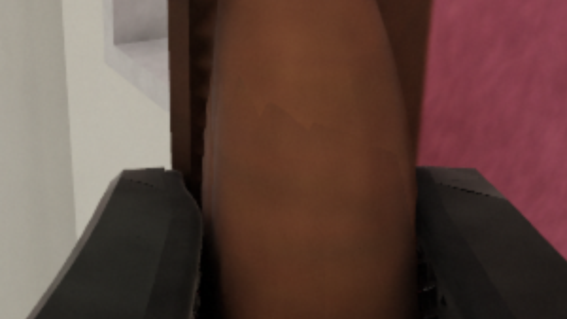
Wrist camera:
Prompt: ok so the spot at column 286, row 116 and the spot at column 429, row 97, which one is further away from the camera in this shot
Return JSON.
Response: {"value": "spot at column 429, row 97"}

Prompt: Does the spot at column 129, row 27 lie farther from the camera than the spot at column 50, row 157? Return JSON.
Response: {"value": false}

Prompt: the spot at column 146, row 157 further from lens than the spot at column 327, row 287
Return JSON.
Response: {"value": true}

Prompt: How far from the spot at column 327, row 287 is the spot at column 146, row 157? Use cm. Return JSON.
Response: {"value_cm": 34.5}

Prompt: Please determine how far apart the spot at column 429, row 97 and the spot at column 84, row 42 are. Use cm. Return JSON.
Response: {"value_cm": 36.7}

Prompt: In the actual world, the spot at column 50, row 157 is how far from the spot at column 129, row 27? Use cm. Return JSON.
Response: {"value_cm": 20.9}

